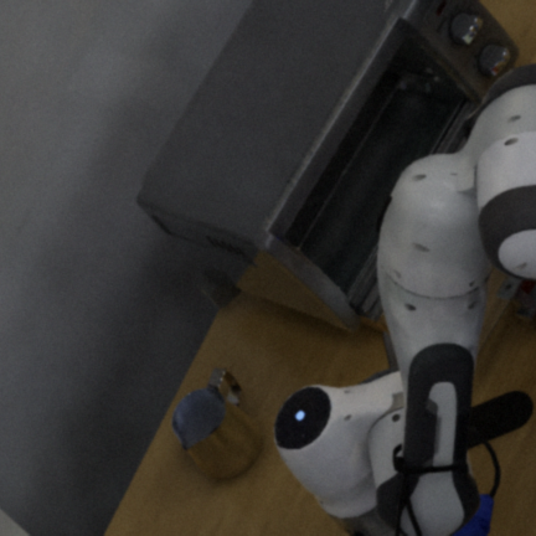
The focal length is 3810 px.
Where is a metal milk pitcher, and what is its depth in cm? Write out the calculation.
Position in the image: (218, 438)
Edge pixels: (189, 392), (254, 462)
Apparent size = √((254 - 189)² + (462 - 392)²) = 96 px
True size ≈ 10.8 cm
Depth = focal length · true size / apparent size = 3810 · 10.8 / 96 = 428.6 cm
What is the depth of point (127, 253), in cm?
462.5
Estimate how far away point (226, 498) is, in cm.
430.1
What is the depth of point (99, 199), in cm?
457.0
